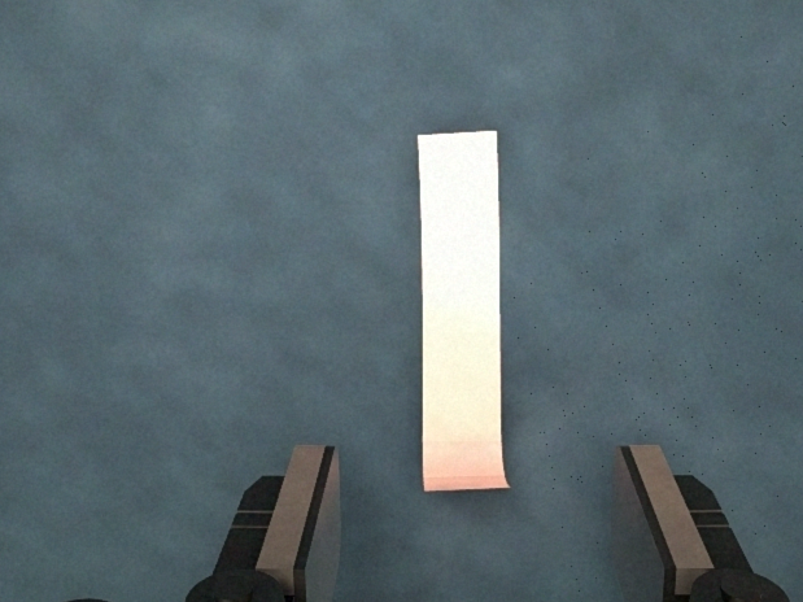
- the small pink strip at [461, 444] grip opening: 1.5 cm
- the small pink strip at [461, 444] depth (from camera): 19.4 cm
- real length of the small pink strip at [461, 444]: 6.6 cm
